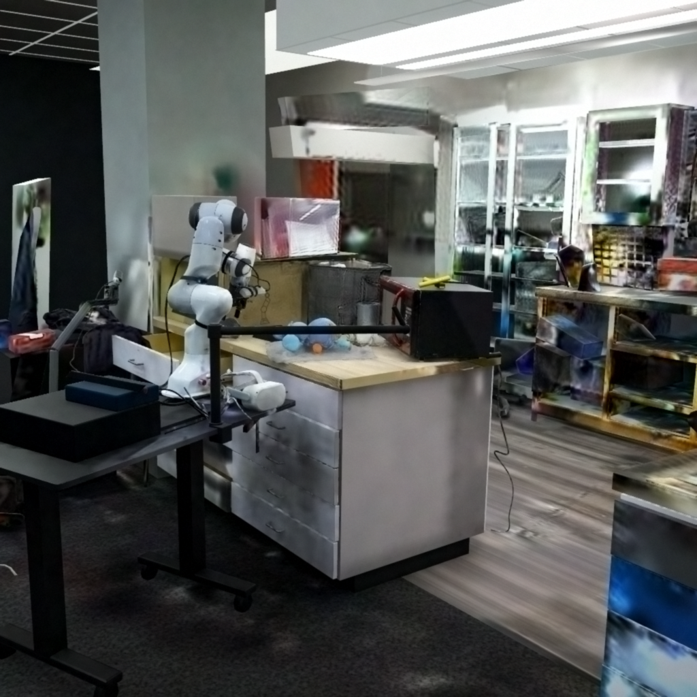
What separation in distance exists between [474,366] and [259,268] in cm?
113.3

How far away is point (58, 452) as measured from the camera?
2.29 meters

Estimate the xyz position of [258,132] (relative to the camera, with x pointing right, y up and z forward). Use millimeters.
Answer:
(-489, 1182, 4386)

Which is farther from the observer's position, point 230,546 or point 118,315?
point 118,315

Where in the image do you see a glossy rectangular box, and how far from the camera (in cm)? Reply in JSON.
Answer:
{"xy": [268, 211], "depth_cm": 370.3}

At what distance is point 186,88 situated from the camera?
161.18 inches

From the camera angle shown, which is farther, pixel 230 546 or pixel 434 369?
pixel 230 546

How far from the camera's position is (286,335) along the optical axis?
319.5 centimetres

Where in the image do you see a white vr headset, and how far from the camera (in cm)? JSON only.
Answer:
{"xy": [262, 399], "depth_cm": 280.2}

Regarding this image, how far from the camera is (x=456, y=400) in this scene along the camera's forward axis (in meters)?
3.22

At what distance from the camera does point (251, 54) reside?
4.29 m

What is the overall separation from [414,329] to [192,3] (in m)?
2.19

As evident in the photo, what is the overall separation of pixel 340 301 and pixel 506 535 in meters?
1.31

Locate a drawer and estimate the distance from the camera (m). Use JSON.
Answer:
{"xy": [319, 553], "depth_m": 3.037}

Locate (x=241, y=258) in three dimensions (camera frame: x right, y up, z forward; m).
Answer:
(-0.445, 0.374, 3.329)

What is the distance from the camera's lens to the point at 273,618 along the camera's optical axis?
9.449ft

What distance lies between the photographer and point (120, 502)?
3967 millimetres

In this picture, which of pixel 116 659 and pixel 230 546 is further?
pixel 230 546

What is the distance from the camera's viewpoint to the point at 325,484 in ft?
9.70

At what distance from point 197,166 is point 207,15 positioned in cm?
75.7
